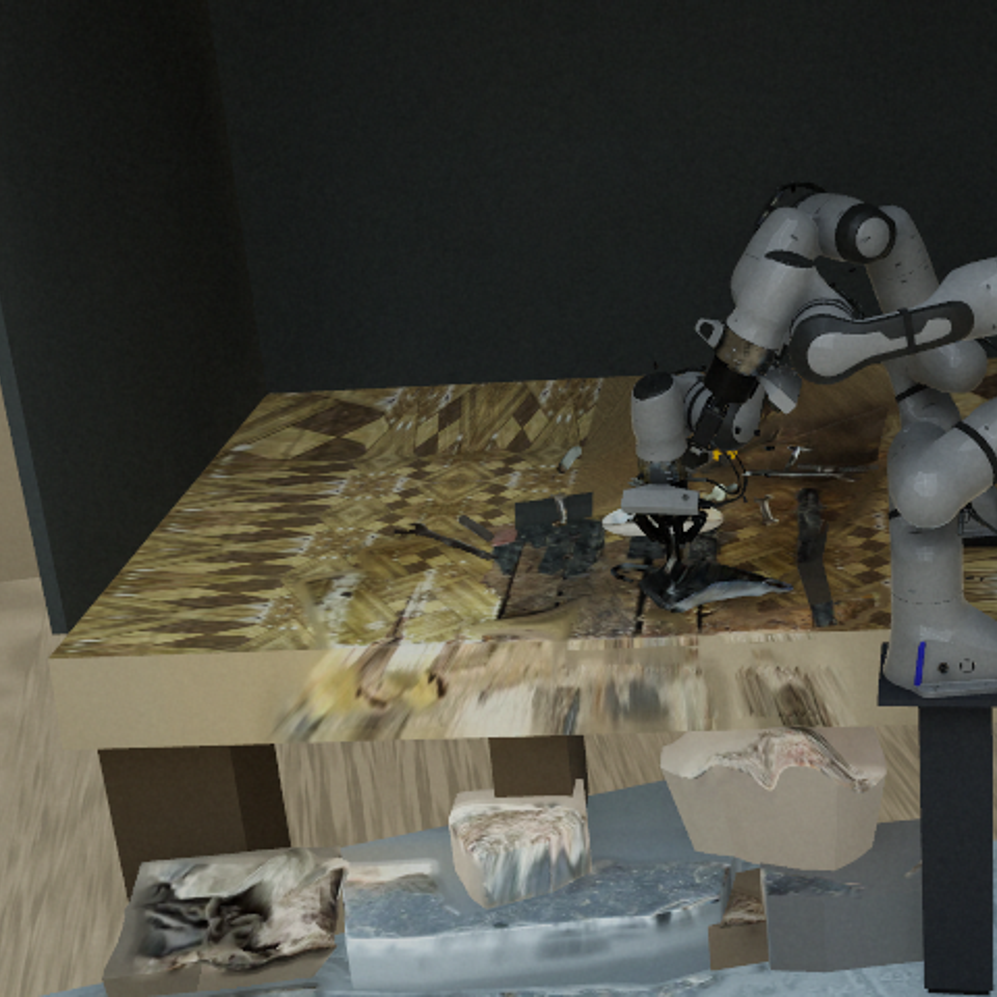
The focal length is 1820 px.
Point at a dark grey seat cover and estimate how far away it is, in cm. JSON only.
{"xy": [688, 595], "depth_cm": 322.1}
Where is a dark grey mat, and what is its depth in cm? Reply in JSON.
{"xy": [590, 541], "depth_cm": 351.0}
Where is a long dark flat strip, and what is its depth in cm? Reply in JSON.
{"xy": [821, 611], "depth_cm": 313.0}
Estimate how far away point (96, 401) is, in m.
3.47
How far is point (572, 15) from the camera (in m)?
4.19
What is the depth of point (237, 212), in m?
4.41
